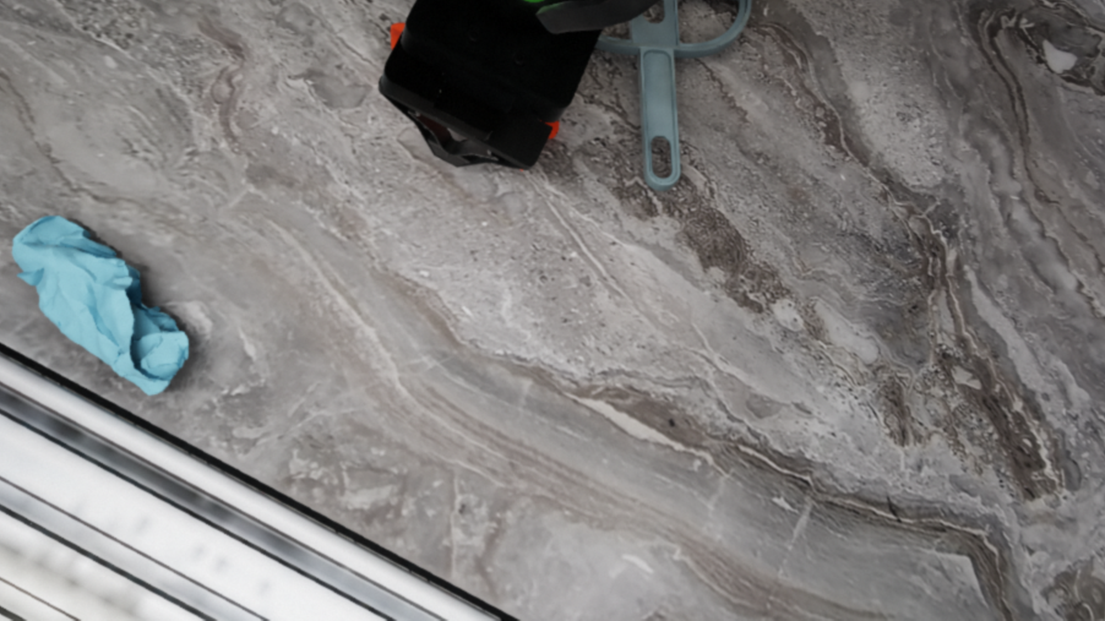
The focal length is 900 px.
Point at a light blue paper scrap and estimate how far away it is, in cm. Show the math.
Position in the image: (94, 310)
Opposite edges: (68, 338), (129, 265)
Size in the image = sqrt((129 - 68)^2 + (338 - 265)^2) = 95 px
Physical size ≈ 3.7 cm
Distance = focal length * physical size / size in the image = 900 * 3.7 / 95 = 35.1 cm
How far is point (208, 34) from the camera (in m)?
0.428
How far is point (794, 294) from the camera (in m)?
0.432
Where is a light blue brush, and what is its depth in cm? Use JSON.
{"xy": [657, 115], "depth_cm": 44.5}
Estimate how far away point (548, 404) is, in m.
0.396
